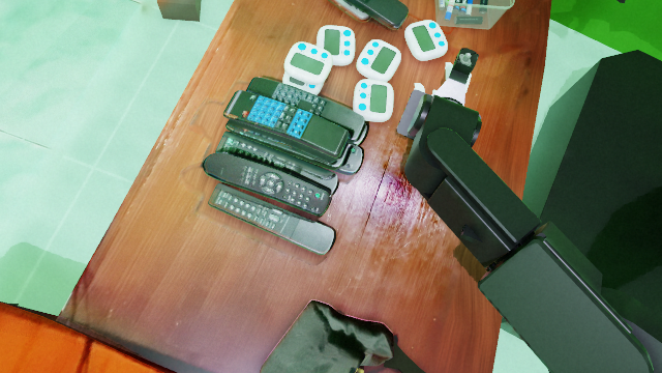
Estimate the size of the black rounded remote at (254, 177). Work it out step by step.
Real size: about 19.7 cm
Endpoints: (204, 159), (328, 204)
Size in the image = sqrt((328 - 204)^2 + (204 - 159)^2) = 132 px
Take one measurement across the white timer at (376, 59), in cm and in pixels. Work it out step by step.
Real size: about 6.7 cm
Endpoints: (361, 52), (396, 69)
Size in the image = sqrt((396 - 361)^2 + (69 - 52)^2) = 39 px
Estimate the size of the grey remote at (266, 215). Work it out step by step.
Real size: about 19.4 cm
Endpoints: (212, 192), (331, 244)
Size in the image = sqrt((331 - 212)^2 + (244 - 192)^2) = 130 px
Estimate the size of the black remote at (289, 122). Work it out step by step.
Real size: about 19.4 cm
Endpoints: (229, 101), (345, 143)
Size in the image = sqrt((345 - 229)^2 + (143 - 101)^2) = 123 px
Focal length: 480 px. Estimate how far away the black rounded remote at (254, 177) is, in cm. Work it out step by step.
Depth = focal length * real size / size in the image = 480 * 19.7 / 132 = 71.6 cm
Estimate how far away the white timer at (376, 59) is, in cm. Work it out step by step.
Depth = focal length * real size / size in the image = 480 * 6.7 / 39 = 82.5 cm
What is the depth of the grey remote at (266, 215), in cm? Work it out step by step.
Depth = focal length * real size / size in the image = 480 * 19.4 / 130 = 71.6 cm
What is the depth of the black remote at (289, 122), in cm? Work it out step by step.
Depth = focal length * real size / size in the image = 480 * 19.4 / 123 = 75.7 cm
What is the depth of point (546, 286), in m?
0.461
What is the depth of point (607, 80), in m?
0.963
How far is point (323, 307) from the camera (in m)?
0.692
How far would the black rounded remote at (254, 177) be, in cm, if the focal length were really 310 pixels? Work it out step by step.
Depth = focal length * real size / size in the image = 310 * 19.7 / 132 = 46.3 cm
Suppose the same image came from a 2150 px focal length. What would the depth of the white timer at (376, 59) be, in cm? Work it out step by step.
Depth = focal length * real size / size in the image = 2150 * 6.7 / 39 = 369.4 cm
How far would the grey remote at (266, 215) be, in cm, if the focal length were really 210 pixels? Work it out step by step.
Depth = focal length * real size / size in the image = 210 * 19.4 / 130 = 31.3 cm
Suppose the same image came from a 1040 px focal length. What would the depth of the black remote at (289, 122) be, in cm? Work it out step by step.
Depth = focal length * real size / size in the image = 1040 * 19.4 / 123 = 164.0 cm
